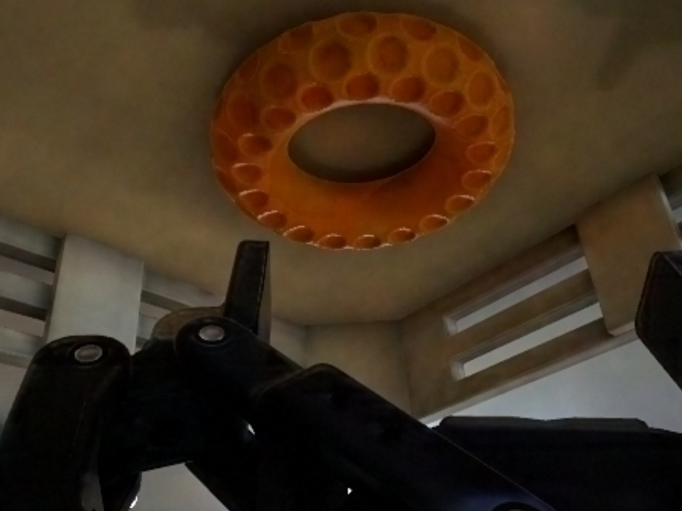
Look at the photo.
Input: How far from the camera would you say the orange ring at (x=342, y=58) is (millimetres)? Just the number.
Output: 170
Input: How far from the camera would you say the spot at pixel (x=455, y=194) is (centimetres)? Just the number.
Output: 21
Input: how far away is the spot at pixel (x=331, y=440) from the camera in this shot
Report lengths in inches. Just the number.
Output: 3
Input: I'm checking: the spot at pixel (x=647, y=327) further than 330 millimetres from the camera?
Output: nope
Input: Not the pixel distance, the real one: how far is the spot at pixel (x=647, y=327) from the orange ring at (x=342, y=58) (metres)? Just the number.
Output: 0.10
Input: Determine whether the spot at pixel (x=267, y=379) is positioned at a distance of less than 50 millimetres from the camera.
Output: nope
